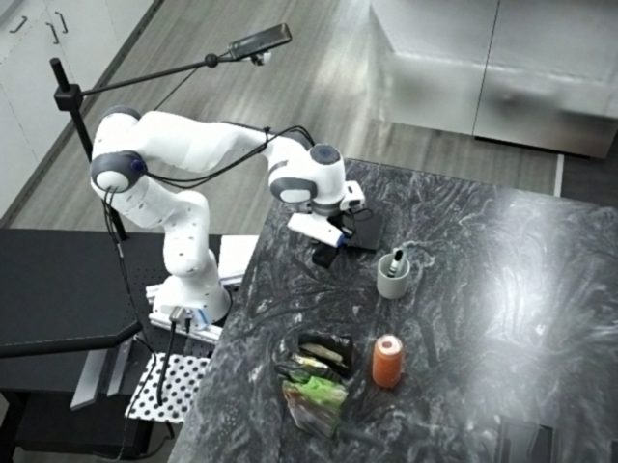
| Euclidean distance the orange can at pixel (391, 354) to the white cup at pixel (388, 291) | 28 centimetres |
| the orange can at pixel (391, 354)/the white cup at pixel (388, 291) closer to camera | the orange can |
| d(the spot at (207, 257), the black snack bag at pixel (332, 355)) | 40 centimetres |
